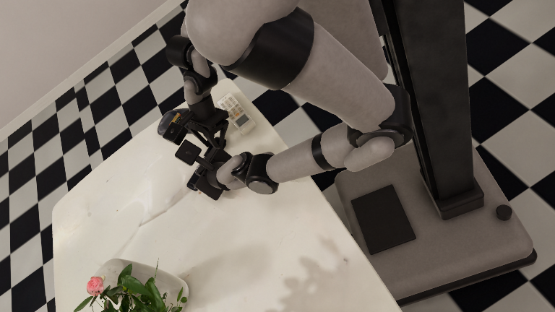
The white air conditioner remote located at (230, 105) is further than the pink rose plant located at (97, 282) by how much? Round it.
47 cm
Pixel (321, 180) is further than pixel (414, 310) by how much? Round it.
38 cm
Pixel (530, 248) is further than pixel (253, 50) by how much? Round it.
75 cm
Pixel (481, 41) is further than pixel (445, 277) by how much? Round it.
54 cm
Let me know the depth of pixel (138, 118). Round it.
243 cm
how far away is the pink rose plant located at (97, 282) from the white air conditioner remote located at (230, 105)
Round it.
58 cm
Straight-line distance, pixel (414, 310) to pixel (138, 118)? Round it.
183 cm
